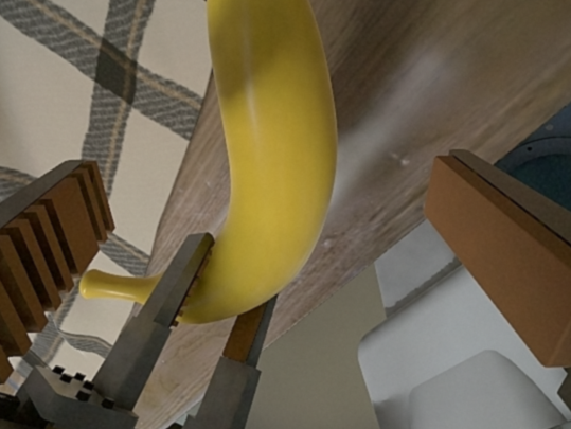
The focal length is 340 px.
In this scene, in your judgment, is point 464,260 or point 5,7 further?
point 5,7

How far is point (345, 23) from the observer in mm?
195

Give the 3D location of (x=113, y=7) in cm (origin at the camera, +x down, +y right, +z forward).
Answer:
(-14.8, -12.3, 23.2)

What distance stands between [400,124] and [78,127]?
0.878ft

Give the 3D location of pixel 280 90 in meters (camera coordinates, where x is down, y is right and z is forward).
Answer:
(-0.030, -0.001, 0.081)

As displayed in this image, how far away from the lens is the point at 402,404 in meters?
0.499

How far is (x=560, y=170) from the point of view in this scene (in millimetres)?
626

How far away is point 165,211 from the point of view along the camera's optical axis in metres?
0.309

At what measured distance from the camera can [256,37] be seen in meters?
0.073

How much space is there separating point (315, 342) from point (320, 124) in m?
1.571

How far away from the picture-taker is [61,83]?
10.92 inches

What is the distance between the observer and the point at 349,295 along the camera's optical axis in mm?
1372

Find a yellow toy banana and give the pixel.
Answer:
(247,13)

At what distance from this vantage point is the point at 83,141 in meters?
0.298

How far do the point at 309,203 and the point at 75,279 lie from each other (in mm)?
372

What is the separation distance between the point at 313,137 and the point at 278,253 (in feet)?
0.152

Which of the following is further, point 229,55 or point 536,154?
point 536,154

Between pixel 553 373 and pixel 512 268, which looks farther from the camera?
pixel 553 373
